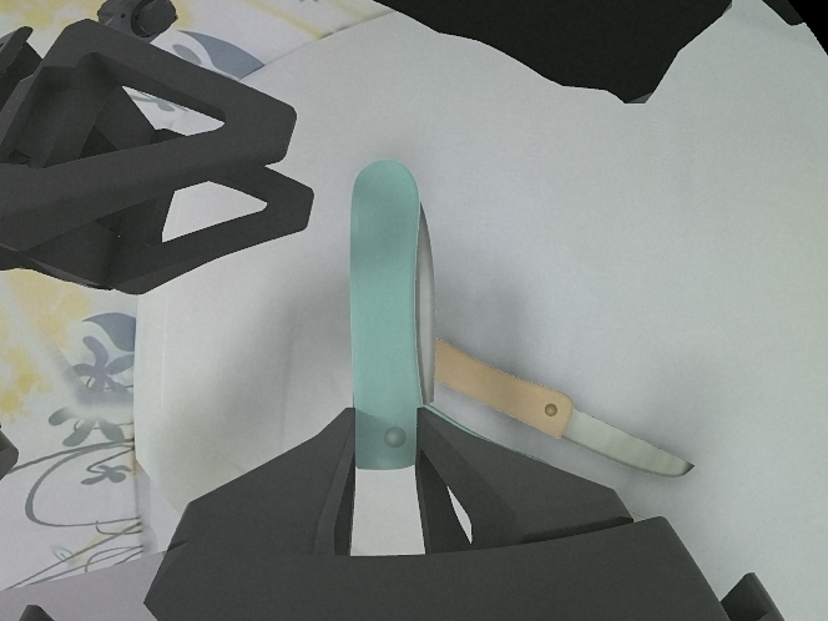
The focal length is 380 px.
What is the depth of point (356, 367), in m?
0.11
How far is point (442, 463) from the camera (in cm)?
8.1
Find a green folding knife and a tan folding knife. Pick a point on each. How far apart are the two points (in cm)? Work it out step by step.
Green folding knife: at (382, 338), depth: about 11.4 cm
Tan folding knife: at (624, 448), depth: about 15.4 cm
Gap across the image: about 13.3 cm
Depth gap = 15.4 - 11.4 = 4.0 cm
Total distance = sqrt(gap across the image^2 + depth gap^2) = sqrt(13.3^2 + 4.0^2) = 13.9 cm
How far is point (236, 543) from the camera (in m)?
0.04
